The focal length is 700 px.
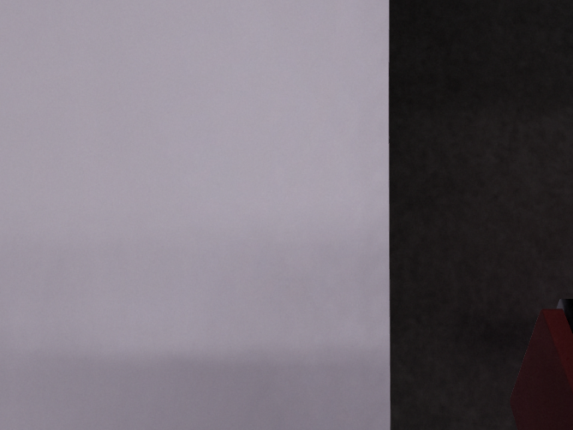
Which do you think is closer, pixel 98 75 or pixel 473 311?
pixel 98 75

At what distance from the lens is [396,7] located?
88.8 centimetres

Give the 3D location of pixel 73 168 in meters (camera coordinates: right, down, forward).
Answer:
(-0.063, -0.014, 0.209)

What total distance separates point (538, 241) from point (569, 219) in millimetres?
47

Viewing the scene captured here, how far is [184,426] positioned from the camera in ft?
0.642

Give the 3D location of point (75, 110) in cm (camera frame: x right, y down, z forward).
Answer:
(-6.3, -3.2, 21.2)

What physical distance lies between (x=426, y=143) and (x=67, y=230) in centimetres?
70.1

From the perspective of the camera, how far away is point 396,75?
87.4cm

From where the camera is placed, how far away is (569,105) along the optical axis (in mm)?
866

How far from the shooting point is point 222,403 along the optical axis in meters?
0.197

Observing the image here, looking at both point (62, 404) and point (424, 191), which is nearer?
point (62, 404)

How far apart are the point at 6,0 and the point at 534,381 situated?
19.1 cm

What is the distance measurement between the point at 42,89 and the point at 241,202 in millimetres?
70

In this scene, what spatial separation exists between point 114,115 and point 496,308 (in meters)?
0.700

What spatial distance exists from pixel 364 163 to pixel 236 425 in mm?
84

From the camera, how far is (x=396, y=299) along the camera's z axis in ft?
2.724

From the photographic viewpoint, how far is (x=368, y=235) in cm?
20.4

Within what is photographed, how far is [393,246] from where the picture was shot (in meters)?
0.840

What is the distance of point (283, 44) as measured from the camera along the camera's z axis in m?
0.215

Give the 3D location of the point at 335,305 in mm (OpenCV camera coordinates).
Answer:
(14, 26, 201)
